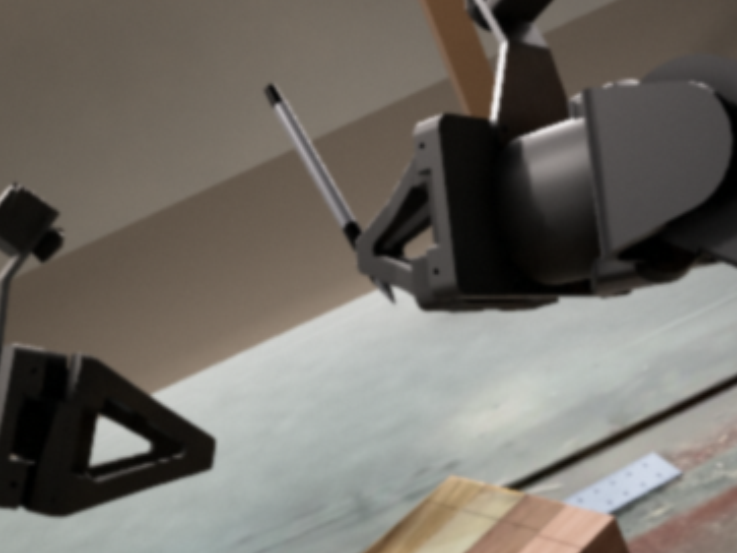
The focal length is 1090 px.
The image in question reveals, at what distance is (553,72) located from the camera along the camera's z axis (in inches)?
16.62

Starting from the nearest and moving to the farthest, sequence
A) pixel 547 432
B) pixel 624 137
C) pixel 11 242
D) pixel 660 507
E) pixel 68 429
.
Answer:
pixel 624 137 → pixel 68 429 → pixel 11 242 → pixel 660 507 → pixel 547 432

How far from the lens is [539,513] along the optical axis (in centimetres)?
44.3

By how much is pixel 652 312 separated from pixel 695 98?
448 mm

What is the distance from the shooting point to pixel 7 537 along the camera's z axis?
0.850m

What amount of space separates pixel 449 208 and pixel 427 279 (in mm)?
30

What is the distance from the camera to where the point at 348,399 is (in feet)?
2.705

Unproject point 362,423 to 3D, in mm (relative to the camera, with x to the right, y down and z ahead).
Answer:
(-4, 105, 776)

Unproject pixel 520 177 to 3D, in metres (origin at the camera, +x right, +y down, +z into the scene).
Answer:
(0.053, -0.034, 0.382)

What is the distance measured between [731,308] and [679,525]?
0.221 m

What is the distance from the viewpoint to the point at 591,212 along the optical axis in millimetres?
361

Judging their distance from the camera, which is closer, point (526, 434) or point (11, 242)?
point (11, 242)

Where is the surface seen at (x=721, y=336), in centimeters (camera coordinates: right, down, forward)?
(21.9, 3.7, 68.1)

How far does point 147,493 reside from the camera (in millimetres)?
819

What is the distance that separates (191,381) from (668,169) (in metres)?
0.735

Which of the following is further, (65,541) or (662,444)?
(65,541)

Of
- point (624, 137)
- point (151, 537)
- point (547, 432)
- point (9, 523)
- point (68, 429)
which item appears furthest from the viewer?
point (9, 523)

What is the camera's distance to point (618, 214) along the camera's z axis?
0.340 metres

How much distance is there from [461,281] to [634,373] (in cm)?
34.3

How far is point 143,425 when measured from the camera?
1.733ft

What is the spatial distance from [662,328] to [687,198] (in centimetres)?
41.7

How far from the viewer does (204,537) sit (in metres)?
0.718

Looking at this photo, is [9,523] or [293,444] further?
[9,523]
